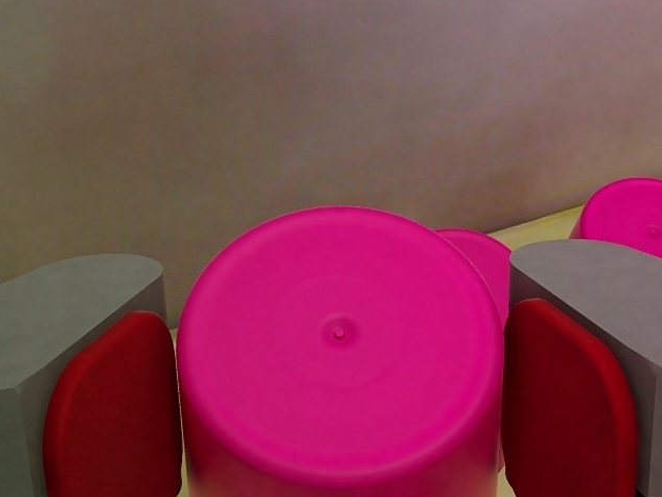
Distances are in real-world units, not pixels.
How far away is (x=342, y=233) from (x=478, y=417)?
3.3 cm

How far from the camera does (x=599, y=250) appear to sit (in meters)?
0.138

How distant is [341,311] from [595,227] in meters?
0.179

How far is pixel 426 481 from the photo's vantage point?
11.9cm

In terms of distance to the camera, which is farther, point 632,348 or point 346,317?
point 346,317

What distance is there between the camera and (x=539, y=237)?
0.394 m

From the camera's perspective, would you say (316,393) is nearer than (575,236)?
Yes

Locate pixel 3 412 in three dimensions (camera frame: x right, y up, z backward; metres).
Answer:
(-0.034, -0.017, -0.102)

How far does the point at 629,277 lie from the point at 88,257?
0.077 meters

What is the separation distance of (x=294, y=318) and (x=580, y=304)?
0.037 metres

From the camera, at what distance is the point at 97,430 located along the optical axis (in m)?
0.113

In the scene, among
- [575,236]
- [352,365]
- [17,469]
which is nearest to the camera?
[17,469]

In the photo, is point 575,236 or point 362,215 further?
point 575,236

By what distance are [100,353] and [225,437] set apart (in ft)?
0.060

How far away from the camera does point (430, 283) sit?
0.132 metres

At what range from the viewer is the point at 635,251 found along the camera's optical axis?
137 mm

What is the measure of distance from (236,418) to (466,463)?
0.099ft

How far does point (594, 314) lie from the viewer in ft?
0.377

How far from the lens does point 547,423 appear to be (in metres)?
0.122

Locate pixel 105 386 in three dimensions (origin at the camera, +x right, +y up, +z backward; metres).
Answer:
(-0.027, -0.016, -0.115)

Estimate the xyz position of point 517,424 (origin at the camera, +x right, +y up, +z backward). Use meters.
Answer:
(0.025, -0.024, -0.131)

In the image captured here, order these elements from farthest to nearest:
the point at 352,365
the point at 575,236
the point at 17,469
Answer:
1. the point at 575,236
2. the point at 352,365
3. the point at 17,469

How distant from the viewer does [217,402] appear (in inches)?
4.77
